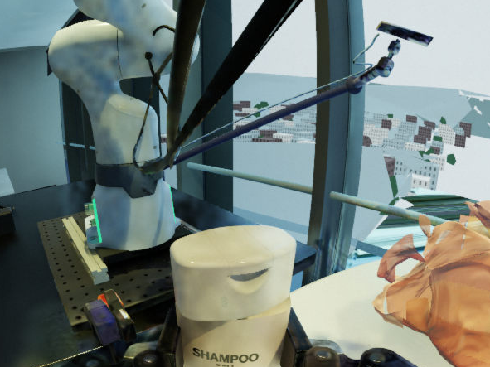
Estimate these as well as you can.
the plastic bag near (463, 327) target offset from the jaw tips: Right 7in, down 1in and forward 1in.
